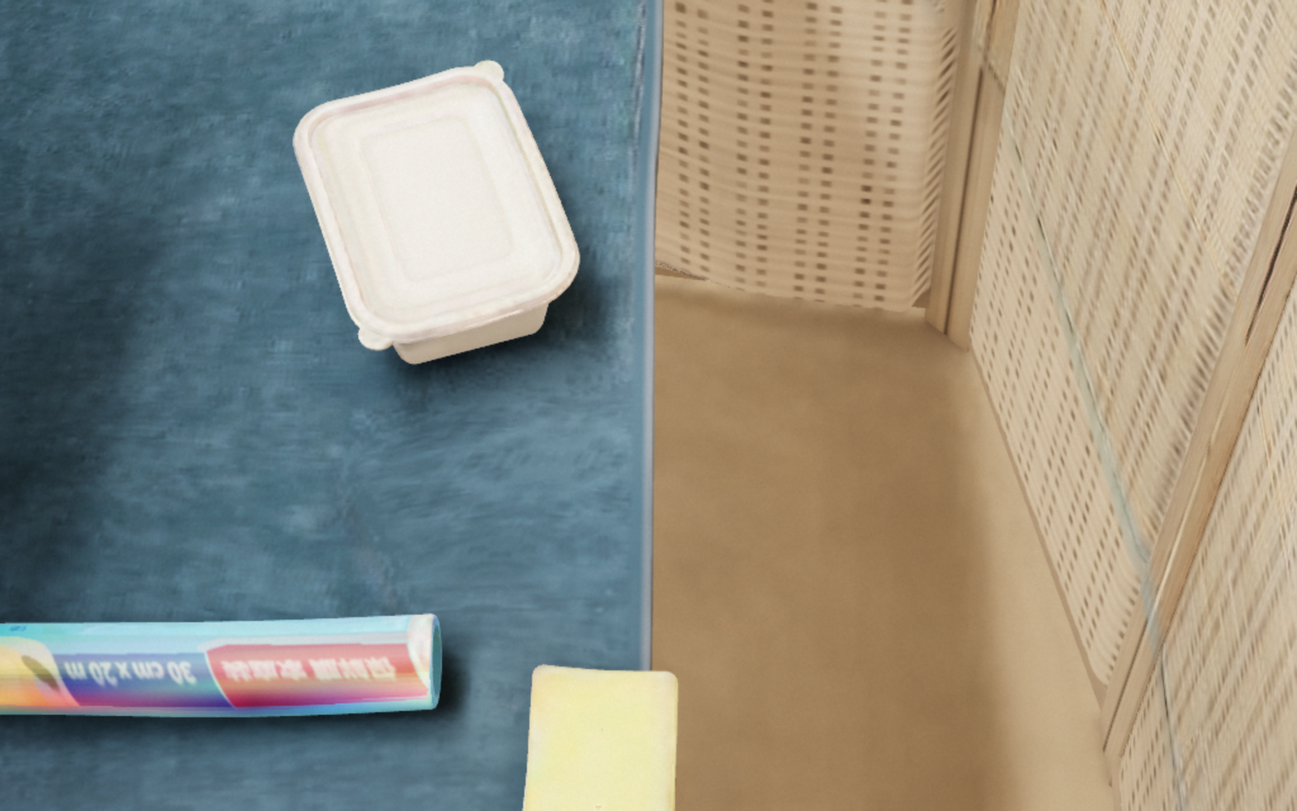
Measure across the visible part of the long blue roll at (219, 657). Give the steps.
Actual size ≈ 4.4 cm
Opposite edges: (219, 622), (221, 717)
Size in pixels = √((221 - 219)² + (717 - 622)²) = 95 px
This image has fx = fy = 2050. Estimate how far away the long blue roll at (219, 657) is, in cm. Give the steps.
Depth = focal length · actual size / size in pixels = 2050 · 4.4 / 95 = 94.9 cm
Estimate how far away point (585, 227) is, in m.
1.176
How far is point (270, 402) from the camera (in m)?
1.103
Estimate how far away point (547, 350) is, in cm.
112.0
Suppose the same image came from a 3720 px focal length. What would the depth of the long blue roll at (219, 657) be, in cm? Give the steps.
Depth = focal length · actual size / size in pixels = 3720 · 4.4 / 95 = 172.3 cm
